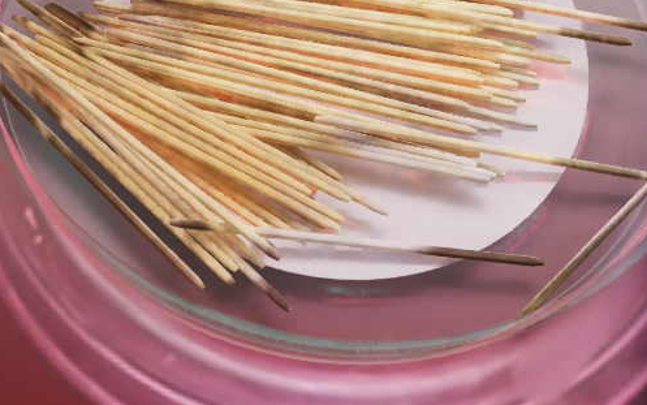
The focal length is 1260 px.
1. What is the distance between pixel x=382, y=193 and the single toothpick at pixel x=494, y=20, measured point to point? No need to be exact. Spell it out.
four centimetres
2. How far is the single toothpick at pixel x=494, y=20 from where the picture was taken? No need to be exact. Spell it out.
twenty-five centimetres
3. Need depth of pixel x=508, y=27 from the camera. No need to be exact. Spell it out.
twenty-five centimetres
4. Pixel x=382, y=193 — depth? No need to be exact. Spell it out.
twenty-four centimetres
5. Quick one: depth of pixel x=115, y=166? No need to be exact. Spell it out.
twenty-three centimetres
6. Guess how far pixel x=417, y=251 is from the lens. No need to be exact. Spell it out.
twenty-three centimetres
